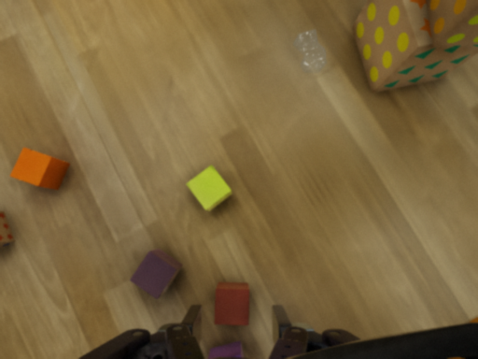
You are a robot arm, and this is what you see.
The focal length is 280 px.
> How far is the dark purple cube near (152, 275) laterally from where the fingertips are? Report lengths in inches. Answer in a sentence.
Lining my fingers up with the dark purple cube near (152, 275) takes a sideways move of 2.5 in left.
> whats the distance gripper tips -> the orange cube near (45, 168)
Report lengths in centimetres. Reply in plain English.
Straight-line range from the fingertips to the orange cube near (45, 168): 18.8 cm.
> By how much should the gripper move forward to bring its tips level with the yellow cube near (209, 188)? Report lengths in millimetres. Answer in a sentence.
In the gripper's forward direction, the gap from the tips to the yellow cube near (209, 188) measures 20 mm.
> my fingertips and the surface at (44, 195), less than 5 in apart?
nope
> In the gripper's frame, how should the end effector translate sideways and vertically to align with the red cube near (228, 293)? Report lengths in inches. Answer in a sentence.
To center the red cube near (228, 293) on the tool axis, the gripper moves 0.3 in left and 0.5 in up.
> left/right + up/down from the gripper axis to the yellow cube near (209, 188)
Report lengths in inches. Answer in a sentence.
To line the gripper up with the yellow cube near (209, 188) in its own frame, it should move 0.9 in left and 3.6 in up.
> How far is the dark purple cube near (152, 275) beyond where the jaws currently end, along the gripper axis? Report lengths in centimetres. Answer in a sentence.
The gripper's remaining advance to be level with the dark purple cube near (152, 275) is 1.9 cm.
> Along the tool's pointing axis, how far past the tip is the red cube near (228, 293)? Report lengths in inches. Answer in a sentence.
The forward distance from the fingertips along the gripper's axis to the red cube near (228, 293) is 0.7 in.
